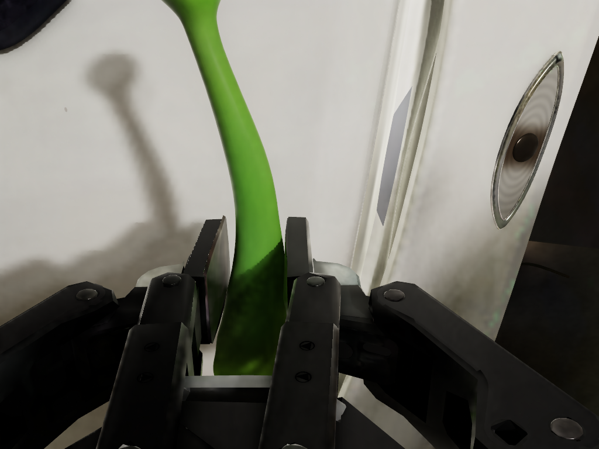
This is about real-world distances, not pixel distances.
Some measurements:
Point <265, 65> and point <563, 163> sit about 44.5 inches from each other.
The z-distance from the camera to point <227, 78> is 5.9 inches.
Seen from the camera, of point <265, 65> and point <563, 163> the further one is point <563, 163>.
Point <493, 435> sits 3.8 inches from the camera.
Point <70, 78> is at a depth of 10.0 inches.
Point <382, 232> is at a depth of 13.0 inches.
